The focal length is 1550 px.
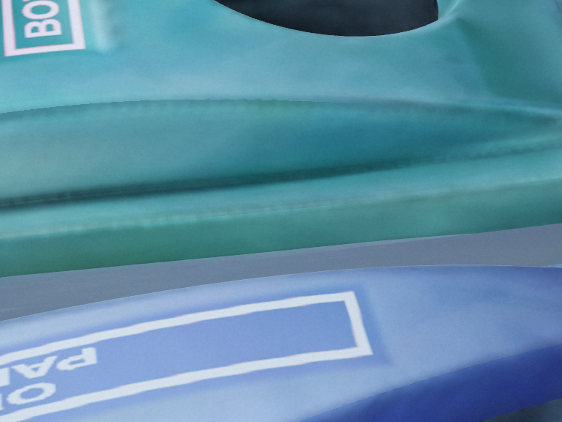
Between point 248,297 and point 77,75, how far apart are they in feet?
0.42

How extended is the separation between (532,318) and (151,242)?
0.16 meters

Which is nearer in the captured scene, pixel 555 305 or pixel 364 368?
pixel 364 368

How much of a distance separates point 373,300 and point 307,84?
112 millimetres

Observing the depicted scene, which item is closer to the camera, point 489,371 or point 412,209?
point 489,371

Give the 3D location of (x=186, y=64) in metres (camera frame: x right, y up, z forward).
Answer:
(-0.038, 0.059, 0.625)

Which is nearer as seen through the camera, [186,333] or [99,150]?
[186,333]

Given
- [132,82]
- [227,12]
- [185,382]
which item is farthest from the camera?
[227,12]

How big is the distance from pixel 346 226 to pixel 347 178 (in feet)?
0.07

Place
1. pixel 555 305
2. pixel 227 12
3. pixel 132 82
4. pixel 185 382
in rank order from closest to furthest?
1. pixel 185 382
2. pixel 555 305
3. pixel 132 82
4. pixel 227 12

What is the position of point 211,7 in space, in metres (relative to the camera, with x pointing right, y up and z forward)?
(-0.030, 0.086, 0.658)

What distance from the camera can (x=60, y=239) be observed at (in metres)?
0.62

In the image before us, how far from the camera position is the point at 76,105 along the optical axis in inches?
23.85

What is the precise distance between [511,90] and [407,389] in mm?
177

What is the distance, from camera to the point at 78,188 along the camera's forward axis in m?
0.63

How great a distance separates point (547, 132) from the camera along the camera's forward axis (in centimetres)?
64.7

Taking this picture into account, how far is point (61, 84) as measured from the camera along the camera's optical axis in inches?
24.12

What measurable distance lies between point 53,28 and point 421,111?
155mm

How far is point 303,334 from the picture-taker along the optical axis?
1.761ft

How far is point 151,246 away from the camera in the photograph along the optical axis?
62.9cm

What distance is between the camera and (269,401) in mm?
510

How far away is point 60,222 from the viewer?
61.8 centimetres

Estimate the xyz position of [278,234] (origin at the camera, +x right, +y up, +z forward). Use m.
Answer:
(-0.001, -0.010, 0.635)
